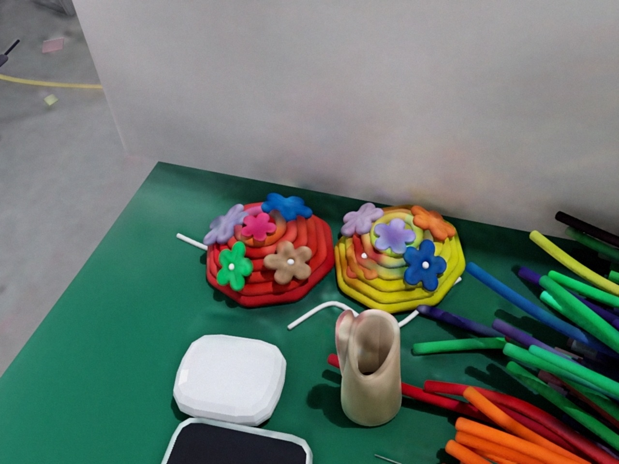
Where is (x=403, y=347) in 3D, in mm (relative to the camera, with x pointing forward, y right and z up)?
(431, 53, -66)

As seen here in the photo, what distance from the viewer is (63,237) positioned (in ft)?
4.944

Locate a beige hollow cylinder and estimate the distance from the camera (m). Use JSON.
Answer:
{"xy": [360, 355], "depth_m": 0.392}

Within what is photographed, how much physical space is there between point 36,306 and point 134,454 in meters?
1.073

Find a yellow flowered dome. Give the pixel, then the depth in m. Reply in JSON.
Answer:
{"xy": [408, 253], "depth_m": 0.437}

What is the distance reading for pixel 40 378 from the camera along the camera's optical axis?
44.7 centimetres

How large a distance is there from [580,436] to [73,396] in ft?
0.906

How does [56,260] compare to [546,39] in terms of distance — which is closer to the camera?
[546,39]

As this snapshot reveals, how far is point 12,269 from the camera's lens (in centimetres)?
146.7

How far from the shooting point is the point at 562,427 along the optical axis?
363 millimetres

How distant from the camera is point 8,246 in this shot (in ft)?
4.950

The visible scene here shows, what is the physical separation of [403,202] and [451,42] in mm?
129

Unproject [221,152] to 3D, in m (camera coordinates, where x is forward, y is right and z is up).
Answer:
(0.525, -0.061, 0.055)

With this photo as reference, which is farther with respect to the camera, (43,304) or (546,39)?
(43,304)

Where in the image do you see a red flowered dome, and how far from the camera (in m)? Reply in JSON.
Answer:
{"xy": [282, 237], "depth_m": 0.462}

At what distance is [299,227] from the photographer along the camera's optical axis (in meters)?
0.470

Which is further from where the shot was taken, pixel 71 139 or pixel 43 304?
pixel 71 139

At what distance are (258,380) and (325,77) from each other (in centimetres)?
17.8

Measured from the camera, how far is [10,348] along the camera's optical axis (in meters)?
1.347

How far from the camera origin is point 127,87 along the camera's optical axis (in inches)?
20.13
